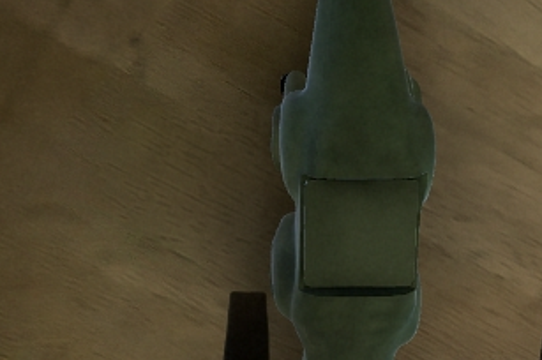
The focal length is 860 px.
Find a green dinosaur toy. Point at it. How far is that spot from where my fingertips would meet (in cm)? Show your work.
Where the fingertips would meet: at (399, 334), depth ≈ 17.2 cm
Green dinosaur toy: at (383, 129), depth ≈ 21.9 cm
Ahead = object depth - fingertip depth = 21.9 - 17.2 = 4.7 cm
Right of the fingertips ≈ 0.3 cm
Down from the fingertips ≈ -4.7 cm
Total distance = √(ahead² + right² + down²) = √(4.7² + 0.3² + (-4.7)²) = 6.7 cm
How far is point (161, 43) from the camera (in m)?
0.263
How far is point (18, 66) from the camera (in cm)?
26.4
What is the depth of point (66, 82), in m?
0.266
